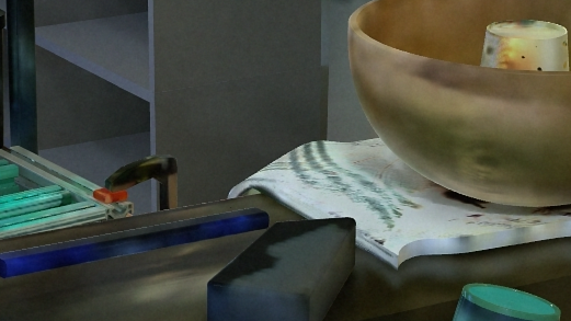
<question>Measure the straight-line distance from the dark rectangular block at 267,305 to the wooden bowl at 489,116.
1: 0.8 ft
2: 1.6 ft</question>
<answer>1</answer>
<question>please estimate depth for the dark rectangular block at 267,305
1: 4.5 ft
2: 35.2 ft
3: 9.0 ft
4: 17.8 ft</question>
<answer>1</answer>
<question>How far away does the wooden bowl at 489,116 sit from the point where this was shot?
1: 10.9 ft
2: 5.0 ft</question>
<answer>2</answer>
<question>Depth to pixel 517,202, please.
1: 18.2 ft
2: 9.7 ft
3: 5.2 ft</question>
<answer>3</answer>
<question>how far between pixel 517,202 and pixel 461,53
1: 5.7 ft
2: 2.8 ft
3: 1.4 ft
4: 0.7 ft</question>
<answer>4</answer>
